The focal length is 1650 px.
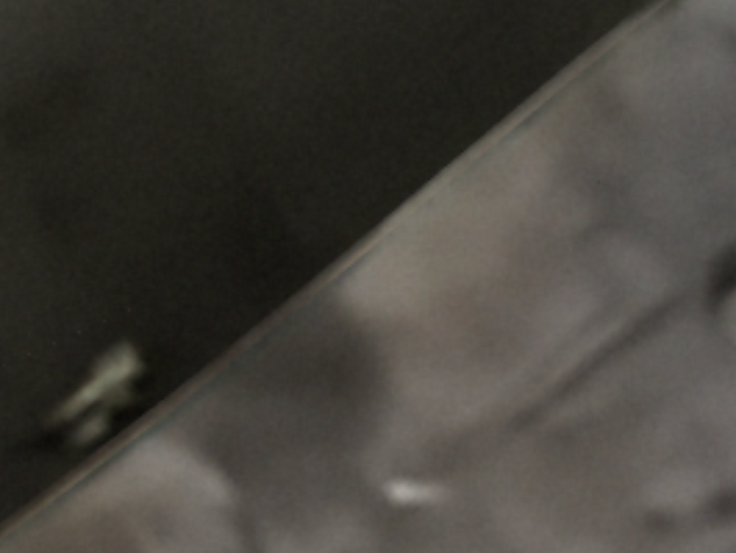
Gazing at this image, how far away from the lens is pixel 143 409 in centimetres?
21.8

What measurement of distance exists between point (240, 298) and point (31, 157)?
0.032 meters

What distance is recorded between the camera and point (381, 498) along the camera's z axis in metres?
0.191

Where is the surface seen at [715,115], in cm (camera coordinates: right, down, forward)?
(3.9, -1.8, 18.3)

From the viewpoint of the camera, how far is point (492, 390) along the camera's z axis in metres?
0.188

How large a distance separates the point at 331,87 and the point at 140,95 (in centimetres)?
2.4

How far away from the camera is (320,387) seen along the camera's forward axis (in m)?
0.192

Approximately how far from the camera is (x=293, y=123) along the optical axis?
214 mm

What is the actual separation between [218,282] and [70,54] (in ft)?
0.111

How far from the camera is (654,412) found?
0.606 feet

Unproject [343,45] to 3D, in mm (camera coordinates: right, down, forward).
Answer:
(-3, -29, 213)

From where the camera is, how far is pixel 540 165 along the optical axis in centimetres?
18.6

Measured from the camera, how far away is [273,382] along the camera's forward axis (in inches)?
7.59

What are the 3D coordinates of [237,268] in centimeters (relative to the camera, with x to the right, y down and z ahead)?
(-1.6, -0.1, 21.5)

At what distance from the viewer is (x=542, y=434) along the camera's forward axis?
0.187 meters
